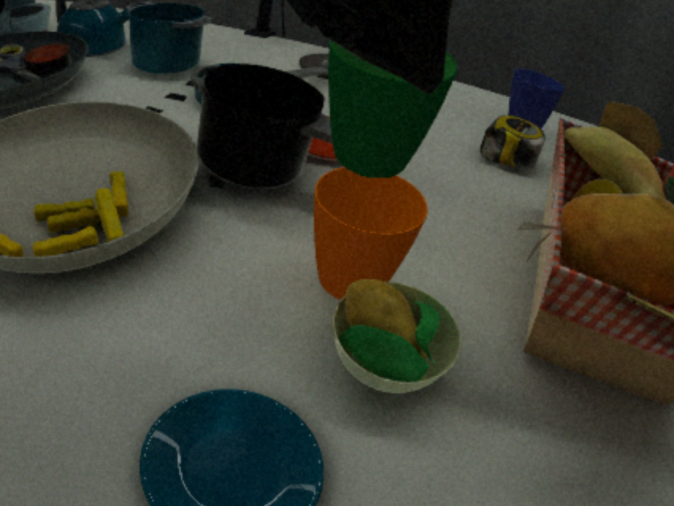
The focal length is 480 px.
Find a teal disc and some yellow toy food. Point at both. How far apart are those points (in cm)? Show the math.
Teal disc: at (241, 468), depth ≈ 22.9 cm
Yellow toy food: at (395, 343), depth ≈ 26.8 cm
Gap across the image ≈ 10.6 cm
Depth gap = 26.8 − 22.9 = 3.9 cm
Distance = √(gap across the image² + depth gap²) = √(10.6² + 3.9²) = 11.3 cm
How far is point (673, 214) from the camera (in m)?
0.240
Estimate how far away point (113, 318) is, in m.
0.304
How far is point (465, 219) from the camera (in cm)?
45.7
